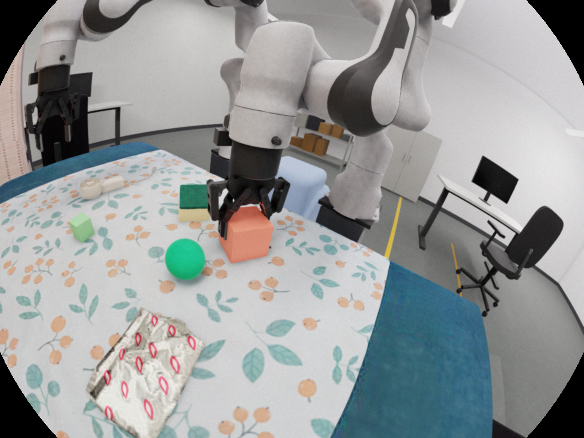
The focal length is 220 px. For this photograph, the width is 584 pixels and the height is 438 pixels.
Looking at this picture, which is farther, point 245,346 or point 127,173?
point 127,173

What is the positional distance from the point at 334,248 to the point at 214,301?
0.276m

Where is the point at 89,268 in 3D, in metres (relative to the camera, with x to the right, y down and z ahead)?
(-0.331, 0.081, 0.247)

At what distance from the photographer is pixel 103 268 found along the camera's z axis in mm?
260

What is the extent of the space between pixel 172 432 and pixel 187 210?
0.380 meters

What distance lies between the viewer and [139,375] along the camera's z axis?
15.8cm

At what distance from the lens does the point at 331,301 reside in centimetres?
33.9

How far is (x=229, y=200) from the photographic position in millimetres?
343

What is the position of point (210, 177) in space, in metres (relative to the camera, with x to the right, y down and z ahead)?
(-0.245, -0.124, 0.624)

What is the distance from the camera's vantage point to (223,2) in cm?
39.6

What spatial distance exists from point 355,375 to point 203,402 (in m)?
0.189

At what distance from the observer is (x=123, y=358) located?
0.165 metres

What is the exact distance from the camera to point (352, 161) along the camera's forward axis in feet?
1.859

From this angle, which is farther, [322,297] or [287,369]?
[322,297]

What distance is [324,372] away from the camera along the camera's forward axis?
0.760 feet

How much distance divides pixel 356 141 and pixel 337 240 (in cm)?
26.6

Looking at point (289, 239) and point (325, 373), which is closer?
point (325, 373)

